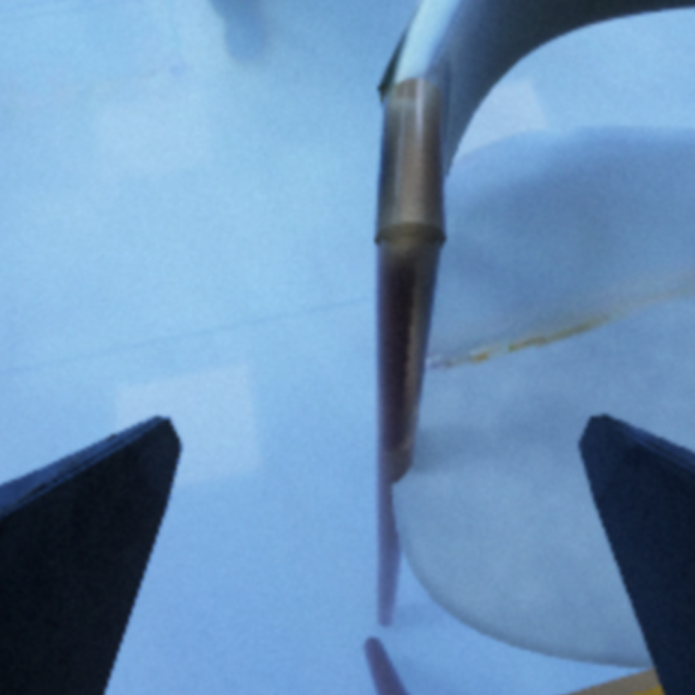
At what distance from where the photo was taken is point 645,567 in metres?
0.096

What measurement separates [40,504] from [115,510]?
21mm

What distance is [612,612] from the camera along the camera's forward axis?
1.210 ft

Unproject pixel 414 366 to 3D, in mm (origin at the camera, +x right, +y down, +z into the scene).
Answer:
(39, 6, 296)

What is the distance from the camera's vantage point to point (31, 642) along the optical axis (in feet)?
0.258

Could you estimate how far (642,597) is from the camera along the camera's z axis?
98 mm

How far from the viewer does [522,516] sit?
38.7 centimetres

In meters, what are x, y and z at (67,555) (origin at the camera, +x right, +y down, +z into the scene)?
(-0.039, 0.028, 0.085)

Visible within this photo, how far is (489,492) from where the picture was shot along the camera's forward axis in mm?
393

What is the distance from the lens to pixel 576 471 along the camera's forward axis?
1.280ft

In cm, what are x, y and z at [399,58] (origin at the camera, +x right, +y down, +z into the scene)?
(2.7, -13.9, 24.7)

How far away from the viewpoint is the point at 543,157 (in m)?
0.464

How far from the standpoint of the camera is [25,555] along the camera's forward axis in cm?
7.6

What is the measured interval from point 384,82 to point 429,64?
23mm
